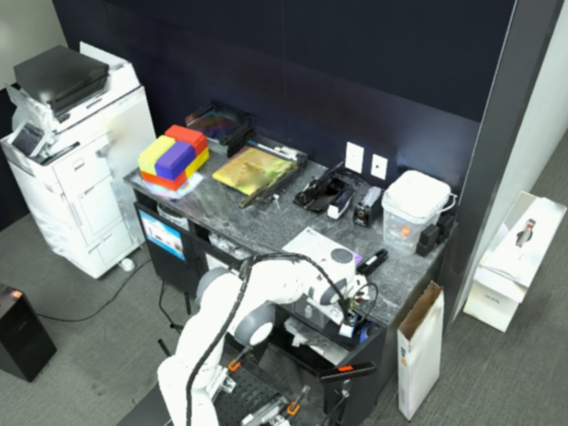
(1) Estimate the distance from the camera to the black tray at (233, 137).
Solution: approx. 2.52 metres
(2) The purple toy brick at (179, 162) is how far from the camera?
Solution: approx. 2.35 metres
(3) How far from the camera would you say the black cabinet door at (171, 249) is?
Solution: approx. 2.67 metres
